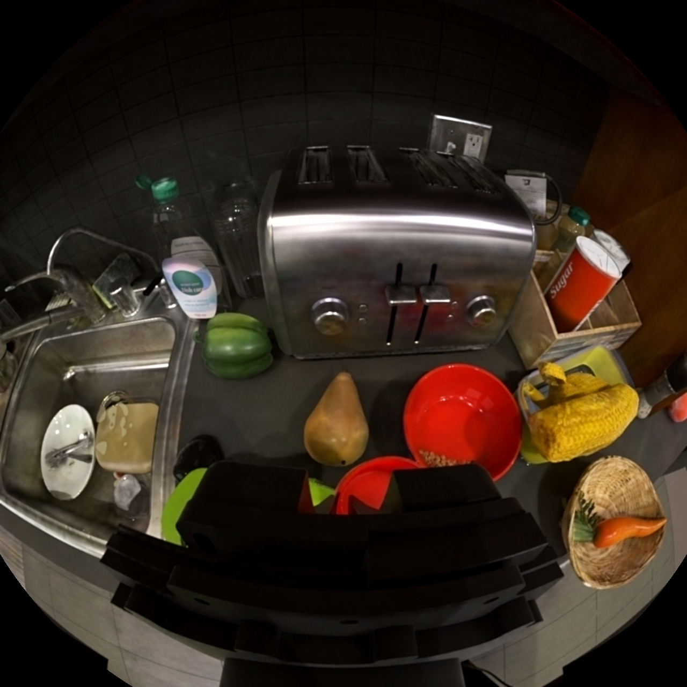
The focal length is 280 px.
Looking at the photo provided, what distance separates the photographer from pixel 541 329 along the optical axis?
31.3 cm

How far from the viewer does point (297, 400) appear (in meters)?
0.334

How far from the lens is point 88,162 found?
0.265m

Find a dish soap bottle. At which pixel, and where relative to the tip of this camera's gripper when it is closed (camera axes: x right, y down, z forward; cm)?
[192,290], offset (-20.3, -16.2, 19.1)

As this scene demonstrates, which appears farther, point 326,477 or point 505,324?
point 505,324

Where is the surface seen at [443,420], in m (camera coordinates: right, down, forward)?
(0.119, 0.092, 0.308)

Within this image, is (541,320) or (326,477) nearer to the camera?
(326,477)

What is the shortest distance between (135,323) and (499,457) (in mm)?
599

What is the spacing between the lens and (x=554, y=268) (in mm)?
361

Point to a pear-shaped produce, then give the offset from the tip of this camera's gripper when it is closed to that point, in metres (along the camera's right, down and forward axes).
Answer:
[341, 444], offset (0.000, 0.003, 0.102)

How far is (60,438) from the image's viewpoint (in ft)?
1.237

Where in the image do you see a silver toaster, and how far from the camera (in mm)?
[402, 217], 221 mm

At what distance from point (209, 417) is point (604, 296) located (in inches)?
21.02

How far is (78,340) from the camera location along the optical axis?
0.410m

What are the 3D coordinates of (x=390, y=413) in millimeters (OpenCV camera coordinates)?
(57, 84, 326)

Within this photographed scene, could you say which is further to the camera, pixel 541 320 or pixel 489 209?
pixel 541 320

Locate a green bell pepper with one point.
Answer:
(238,338)

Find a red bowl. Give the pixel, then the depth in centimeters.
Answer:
(447, 406), 31.9 centimeters

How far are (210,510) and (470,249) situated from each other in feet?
0.889

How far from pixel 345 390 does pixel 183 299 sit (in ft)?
0.862

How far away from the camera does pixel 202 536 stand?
0.036m

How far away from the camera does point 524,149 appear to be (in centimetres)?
35.7
